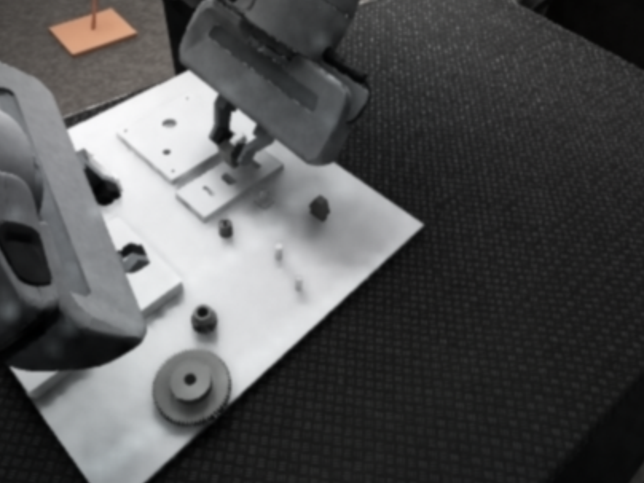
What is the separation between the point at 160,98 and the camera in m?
0.60

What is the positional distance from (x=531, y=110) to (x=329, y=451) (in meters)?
0.53

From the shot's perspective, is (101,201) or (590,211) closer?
(101,201)

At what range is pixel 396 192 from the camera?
0.55m

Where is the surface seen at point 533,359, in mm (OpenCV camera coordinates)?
(187, 105, 438)

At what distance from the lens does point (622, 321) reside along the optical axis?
0.47 meters

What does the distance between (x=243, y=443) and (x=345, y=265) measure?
0.19 meters

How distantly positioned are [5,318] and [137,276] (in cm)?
23.7

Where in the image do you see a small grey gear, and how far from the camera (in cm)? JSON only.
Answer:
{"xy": [201, 316], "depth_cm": 41.9}

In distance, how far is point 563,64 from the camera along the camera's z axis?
743 millimetres

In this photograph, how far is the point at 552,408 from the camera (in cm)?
41.1

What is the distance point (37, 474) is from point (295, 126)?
1.141 ft

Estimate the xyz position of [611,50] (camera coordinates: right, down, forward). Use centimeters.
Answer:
(80.5, -53.4, 140.6)

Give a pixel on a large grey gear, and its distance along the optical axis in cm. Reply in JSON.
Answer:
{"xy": [184, 412], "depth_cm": 36.4}

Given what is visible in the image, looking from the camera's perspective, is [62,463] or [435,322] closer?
[62,463]

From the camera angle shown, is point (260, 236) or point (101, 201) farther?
point (260, 236)

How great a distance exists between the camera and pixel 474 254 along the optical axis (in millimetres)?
509

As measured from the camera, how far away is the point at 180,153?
0.54 meters

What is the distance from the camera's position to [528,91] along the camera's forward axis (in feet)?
2.27
